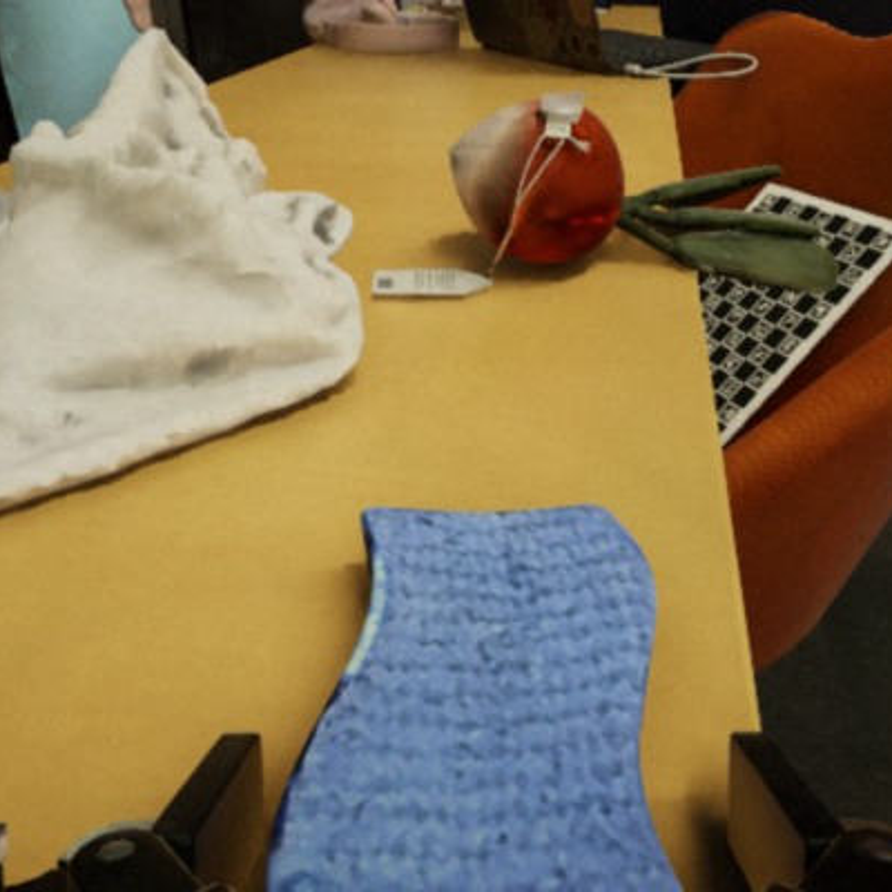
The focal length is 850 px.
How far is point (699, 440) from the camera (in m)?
0.278
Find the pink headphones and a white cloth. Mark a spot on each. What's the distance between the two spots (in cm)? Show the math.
Pink headphones: at (335, 30), depth ≈ 104.6 cm
White cloth: at (81, 366), depth ≈ 26.6 cm
Offset in the image plane ≈ 49.1 cm
Depth offset = 104.6 − 26.6 = 78.0 cm
Distance = √(offset in the image plane² + depth offset²) = √(49.1² + 78.0²) = 92.2 cm
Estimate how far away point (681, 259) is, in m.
0.409
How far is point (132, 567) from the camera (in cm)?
22.1
